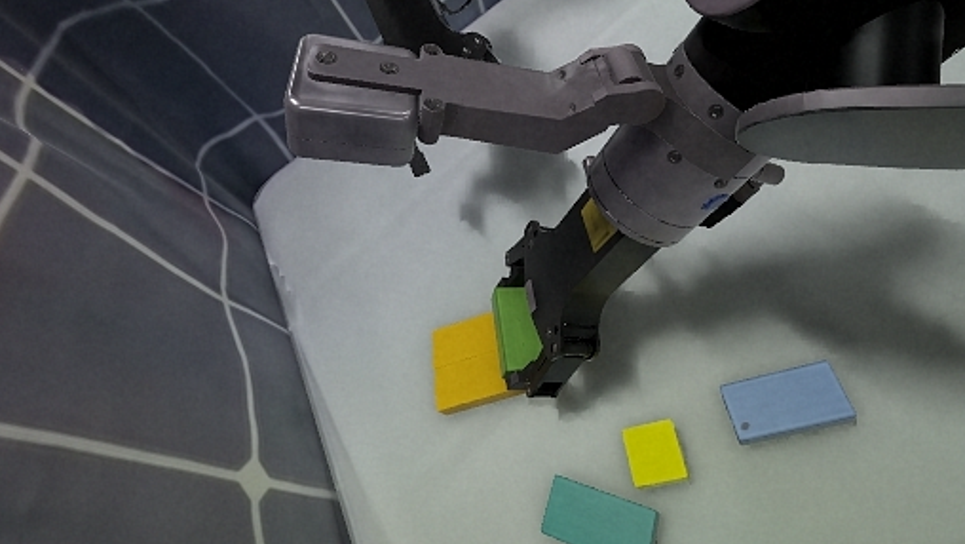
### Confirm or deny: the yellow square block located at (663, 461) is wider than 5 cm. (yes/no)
no

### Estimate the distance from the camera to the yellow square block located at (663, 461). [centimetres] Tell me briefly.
Looks like 27.6 cm.

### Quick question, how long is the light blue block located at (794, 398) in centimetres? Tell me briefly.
around 6.0 cm

